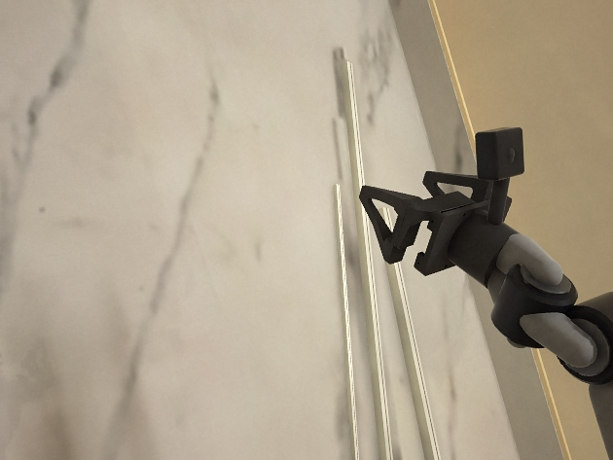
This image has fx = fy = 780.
Between point x=357, y=181 and point x=417, y=391, what's the distance, in m? No need to be exact.
0.4 m
Point x=369, y=308 or point x=463, y=230, which one's closer?
point x=463, y=230
At what distance from the camera does point x=417, y=391 appear, in m? No need to be exact.
1.3 m
